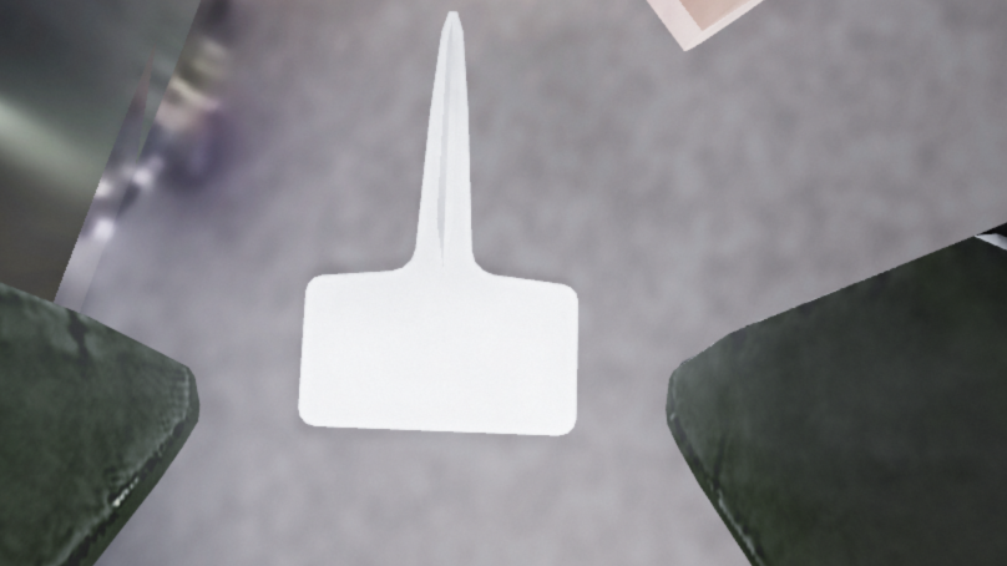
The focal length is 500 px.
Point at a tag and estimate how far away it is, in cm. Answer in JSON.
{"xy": [414, 332], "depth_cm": 11.4}
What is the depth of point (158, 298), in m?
0.117
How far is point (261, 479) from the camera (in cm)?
11.4
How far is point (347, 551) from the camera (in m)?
0.113
